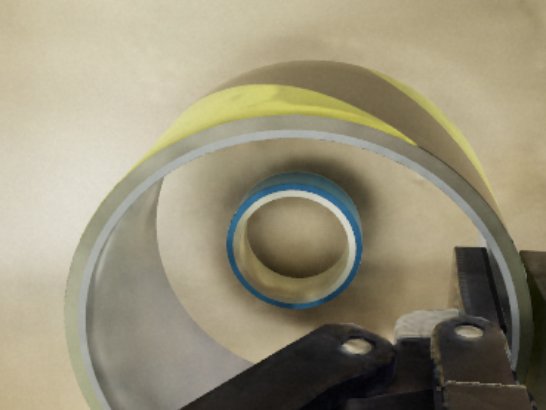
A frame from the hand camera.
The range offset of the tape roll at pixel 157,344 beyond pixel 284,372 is 7.2 cm.
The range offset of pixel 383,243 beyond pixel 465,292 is 7.3 cm.
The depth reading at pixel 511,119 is 20.0 cm.
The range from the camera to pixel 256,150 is 20.9 cm.
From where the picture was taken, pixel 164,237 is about 22.0 cm away.
